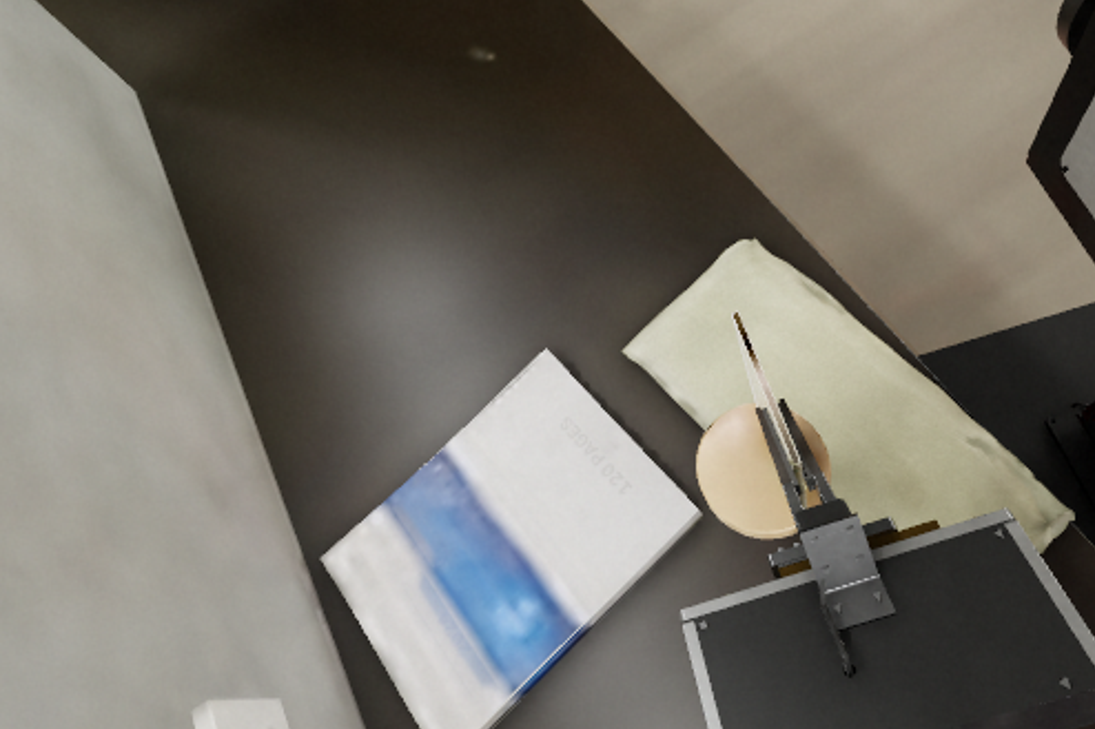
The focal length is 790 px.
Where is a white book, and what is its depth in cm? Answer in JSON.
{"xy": [471, 530], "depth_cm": 74.1}
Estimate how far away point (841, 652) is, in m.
0.333
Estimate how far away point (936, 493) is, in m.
0.675
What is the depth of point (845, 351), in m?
0.752
